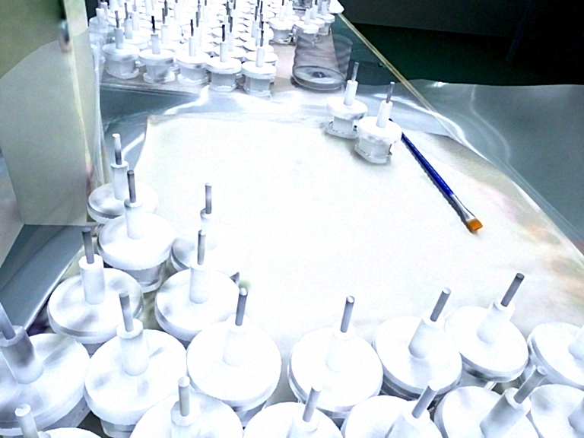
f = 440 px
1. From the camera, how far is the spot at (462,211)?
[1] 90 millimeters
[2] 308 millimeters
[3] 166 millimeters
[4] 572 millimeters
2
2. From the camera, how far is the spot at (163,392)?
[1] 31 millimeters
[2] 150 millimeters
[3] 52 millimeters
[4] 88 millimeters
2
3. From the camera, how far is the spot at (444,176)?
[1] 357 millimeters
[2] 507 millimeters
1
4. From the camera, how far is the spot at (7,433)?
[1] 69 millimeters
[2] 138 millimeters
2
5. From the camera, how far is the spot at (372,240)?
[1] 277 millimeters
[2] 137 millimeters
1
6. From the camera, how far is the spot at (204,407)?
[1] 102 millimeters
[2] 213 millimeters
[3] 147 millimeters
3
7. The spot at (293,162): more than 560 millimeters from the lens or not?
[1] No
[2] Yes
1
